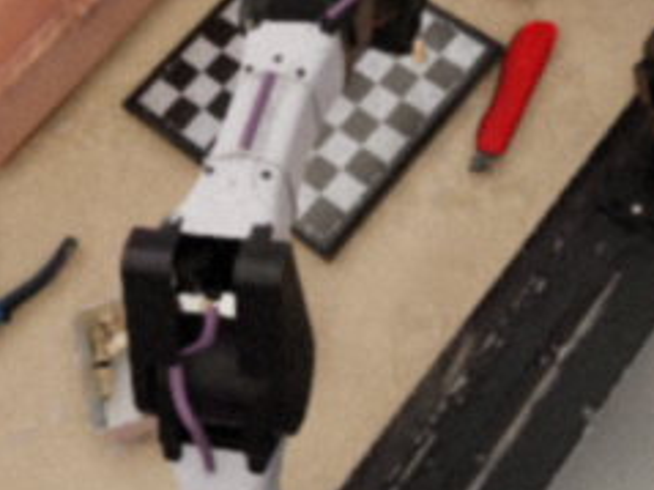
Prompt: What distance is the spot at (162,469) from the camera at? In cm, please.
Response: 89.6 cm

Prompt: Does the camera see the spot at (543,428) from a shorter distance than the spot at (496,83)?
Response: yes

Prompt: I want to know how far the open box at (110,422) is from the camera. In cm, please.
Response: 91.4 cm

